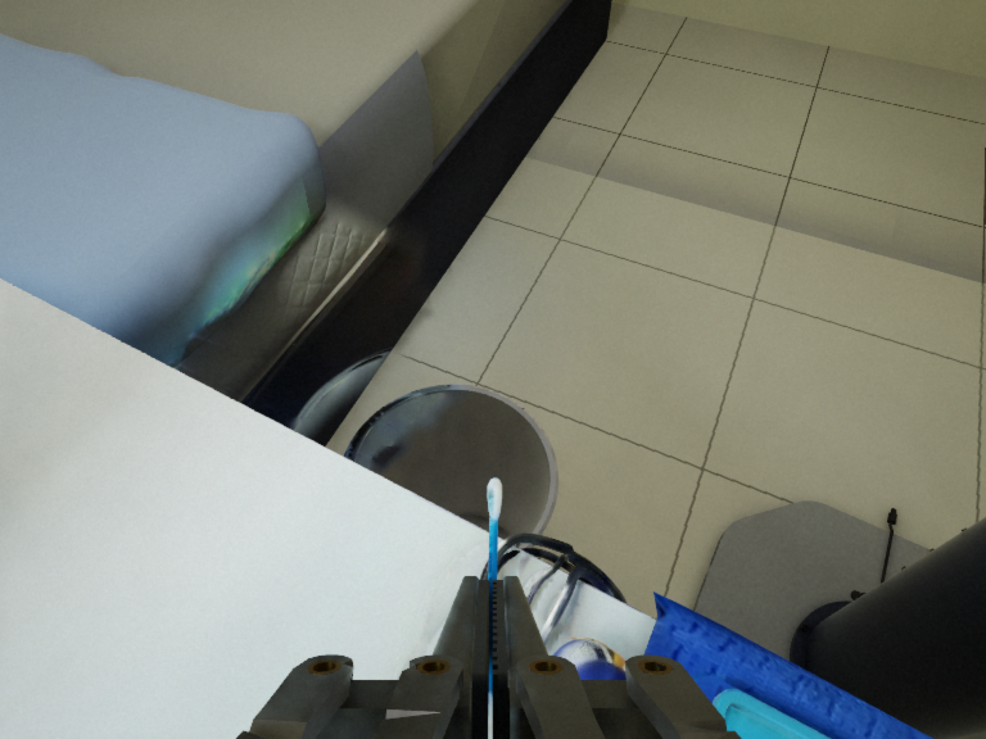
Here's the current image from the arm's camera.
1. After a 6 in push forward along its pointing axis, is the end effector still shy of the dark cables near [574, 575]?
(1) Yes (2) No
(2)
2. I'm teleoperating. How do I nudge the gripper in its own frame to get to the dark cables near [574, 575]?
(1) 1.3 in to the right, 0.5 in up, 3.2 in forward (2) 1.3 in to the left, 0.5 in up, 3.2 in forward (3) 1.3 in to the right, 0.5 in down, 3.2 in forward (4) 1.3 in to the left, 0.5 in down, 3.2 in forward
(3)
